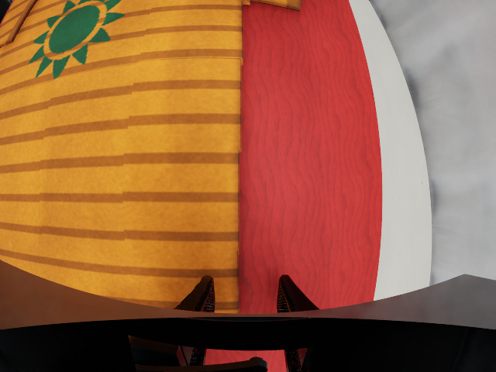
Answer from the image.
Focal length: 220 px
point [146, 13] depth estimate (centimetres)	13.7
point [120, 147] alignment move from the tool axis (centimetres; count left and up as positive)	(8.7, 8.5)
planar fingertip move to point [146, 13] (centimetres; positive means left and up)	(8.6, 20.2)
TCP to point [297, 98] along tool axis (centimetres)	6.0
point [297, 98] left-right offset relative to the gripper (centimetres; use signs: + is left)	-3.9
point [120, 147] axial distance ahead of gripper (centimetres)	2.8
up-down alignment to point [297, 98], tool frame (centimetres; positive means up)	11.9
